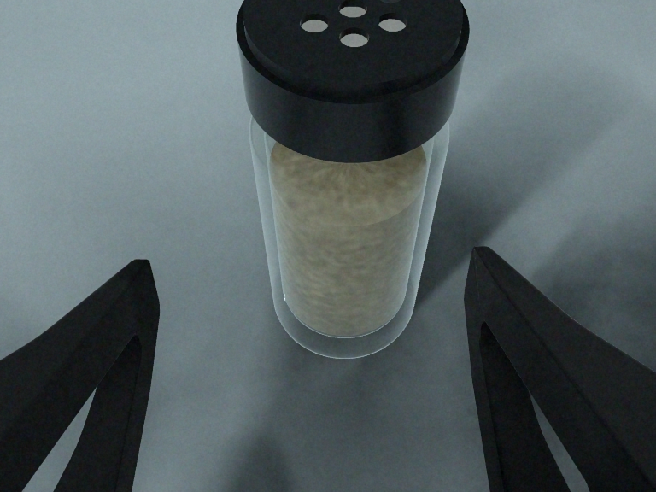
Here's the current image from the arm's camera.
larger camera distance the spot at (131, 173) or the seasoning shaker bottle at (316, 161): spot at (131, 173)
the spot at (511, 339) vs the spot at (468, 281) closest: spot at (511, 339)
the spot at (254, 297) depth value (centimetres): 18.4
camera proximity the spot at (456, 14) vs the spot at (355, 392): spot at (456, 14)
camera-to-spot at (389, 450) distance (centimetres): 16.0
